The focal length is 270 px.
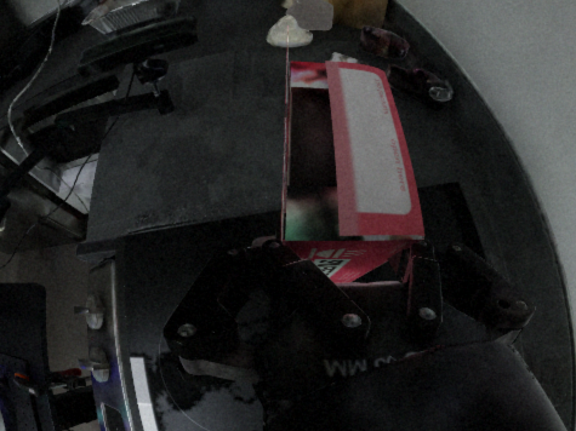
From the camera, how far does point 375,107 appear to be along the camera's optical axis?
0.466ft

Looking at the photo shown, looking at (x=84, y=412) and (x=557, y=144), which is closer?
(x=557, y=144)

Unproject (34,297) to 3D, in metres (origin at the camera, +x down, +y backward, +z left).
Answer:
(0.155, -0.323, 0.469)

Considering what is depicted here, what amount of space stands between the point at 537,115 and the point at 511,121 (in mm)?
54

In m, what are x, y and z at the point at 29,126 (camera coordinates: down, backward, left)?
(-0.343, -0.654, 1.002)

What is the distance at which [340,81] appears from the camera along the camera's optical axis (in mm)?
148

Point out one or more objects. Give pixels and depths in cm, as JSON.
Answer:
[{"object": "dark packet", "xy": [395, 44], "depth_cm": 43.7}, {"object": "pink sweetener box", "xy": [344, 203], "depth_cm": 11.9}, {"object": "stove knob", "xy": [97, 366], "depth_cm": 24.9}]

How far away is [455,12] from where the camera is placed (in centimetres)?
30.7

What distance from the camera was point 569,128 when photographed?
18.4 cm

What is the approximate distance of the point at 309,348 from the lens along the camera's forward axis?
0.235ft

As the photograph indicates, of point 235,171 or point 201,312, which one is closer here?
point 201,312

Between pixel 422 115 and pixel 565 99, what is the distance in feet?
0.875

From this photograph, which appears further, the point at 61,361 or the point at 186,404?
the point at 61,361

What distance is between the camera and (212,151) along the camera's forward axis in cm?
38.9

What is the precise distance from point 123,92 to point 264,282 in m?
0.559

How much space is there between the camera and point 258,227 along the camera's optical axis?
13.33 inches

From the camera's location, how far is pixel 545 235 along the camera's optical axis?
0.236 metres

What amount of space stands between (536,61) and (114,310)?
0.653 m
